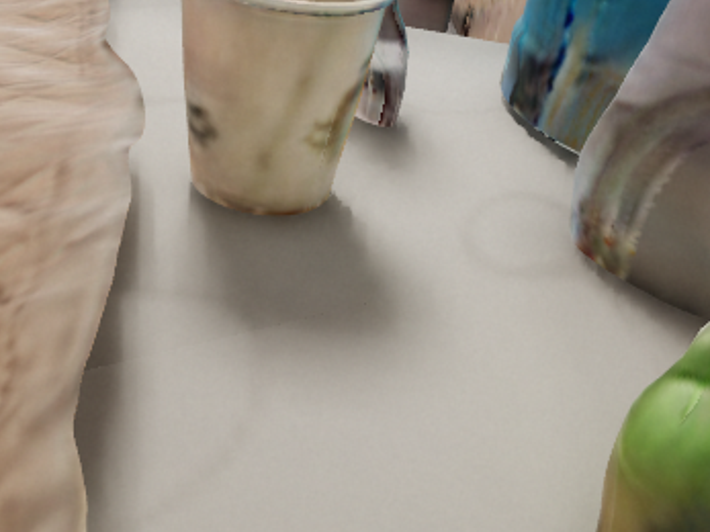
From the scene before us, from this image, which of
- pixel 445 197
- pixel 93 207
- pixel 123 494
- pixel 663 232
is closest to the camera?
pixel 123 494

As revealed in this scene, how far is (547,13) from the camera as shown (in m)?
0.46

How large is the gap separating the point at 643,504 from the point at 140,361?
14.0 centimetres

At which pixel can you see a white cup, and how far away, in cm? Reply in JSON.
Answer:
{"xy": [260, 19], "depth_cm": 32.0}

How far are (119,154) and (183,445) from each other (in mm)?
98

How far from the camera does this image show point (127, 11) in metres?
0.52

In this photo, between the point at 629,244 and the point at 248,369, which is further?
the point at 629,244

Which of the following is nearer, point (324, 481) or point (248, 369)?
point (324, 481)

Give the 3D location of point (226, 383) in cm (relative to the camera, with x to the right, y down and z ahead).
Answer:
(-3.5, 3.2, 28.1)

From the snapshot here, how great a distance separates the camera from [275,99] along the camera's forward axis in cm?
33.5

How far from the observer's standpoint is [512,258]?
1.206ft

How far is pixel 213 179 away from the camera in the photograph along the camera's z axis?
14.23 inches

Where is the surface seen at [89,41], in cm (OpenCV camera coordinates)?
(-10.5, -8.9, 41.4)

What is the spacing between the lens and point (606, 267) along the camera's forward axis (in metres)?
0.37

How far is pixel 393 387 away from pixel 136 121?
128 mm

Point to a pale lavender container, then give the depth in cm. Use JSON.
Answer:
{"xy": [676, 195], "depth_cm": 34.5}

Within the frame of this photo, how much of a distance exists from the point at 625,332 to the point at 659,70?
0.09 meters

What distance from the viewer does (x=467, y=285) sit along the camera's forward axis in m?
0.35

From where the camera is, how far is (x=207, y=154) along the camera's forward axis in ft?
1.17
